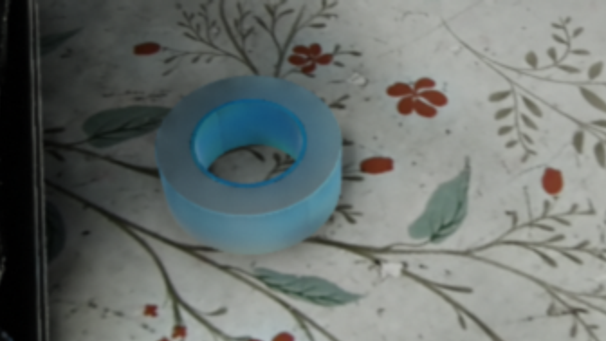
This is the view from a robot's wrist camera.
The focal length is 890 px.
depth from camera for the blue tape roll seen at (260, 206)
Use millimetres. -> The distance from the camera to the blue tape roll seen at (260, 206) is 221 millimetres.
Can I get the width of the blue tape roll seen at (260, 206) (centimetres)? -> Side to side, the width of the blue tape roll seen at (260, 206) is about 4.7 centimetres.
